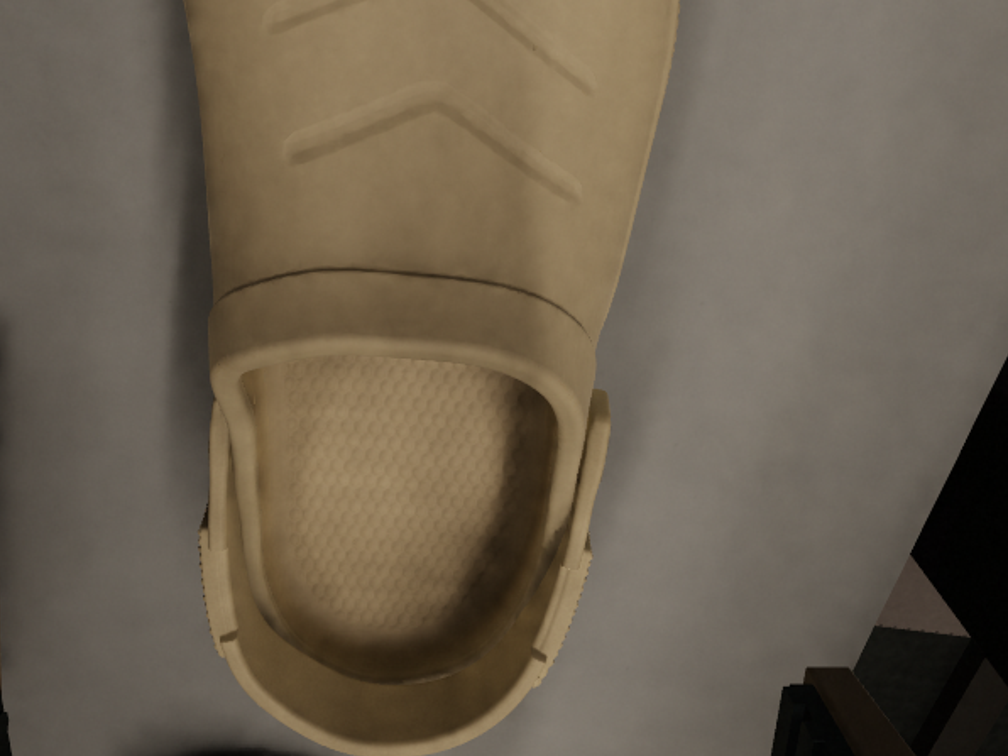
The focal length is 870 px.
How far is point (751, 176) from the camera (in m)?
0.230
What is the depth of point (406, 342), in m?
0.135
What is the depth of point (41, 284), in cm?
24.6
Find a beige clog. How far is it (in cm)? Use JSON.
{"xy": [359, 70], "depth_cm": 14.7}
